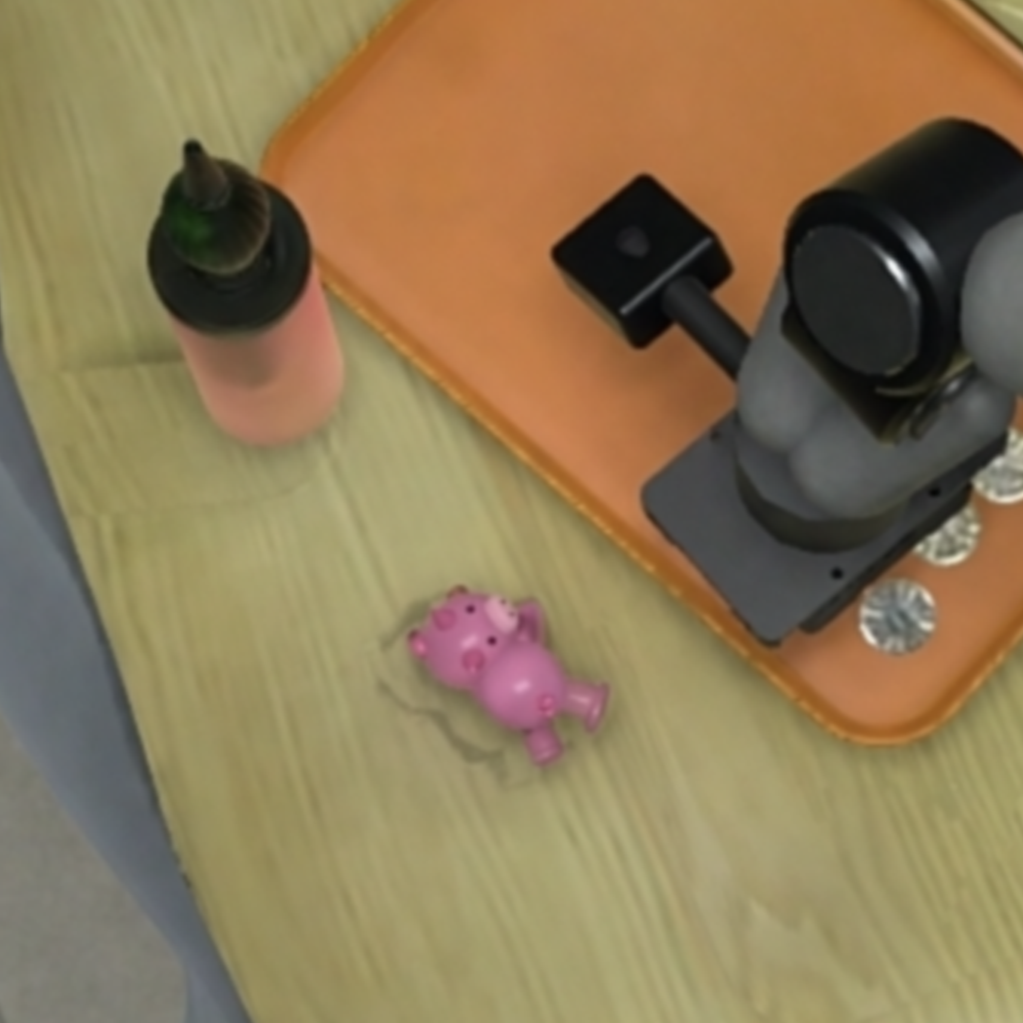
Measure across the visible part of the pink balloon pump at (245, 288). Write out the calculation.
Actual span ≈ 4.7 cm
Opposite edges: (168, 314), (314, 266)
Span in the image = √((314 - 168)² + (314 - 266)²) = 154 px
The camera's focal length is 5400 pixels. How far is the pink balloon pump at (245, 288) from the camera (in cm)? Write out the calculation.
Depth = focal length × actual span / span in the image = 5400 × 4.7 / 154 = 164.8 cm
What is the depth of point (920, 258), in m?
1.490
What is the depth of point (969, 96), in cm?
182.5
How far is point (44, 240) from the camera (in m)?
1.824
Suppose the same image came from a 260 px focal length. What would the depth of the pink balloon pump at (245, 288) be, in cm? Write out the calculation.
Depth = focal length × actual span / span in the image = 260 × 4.7 / 154 = 7.9 cm
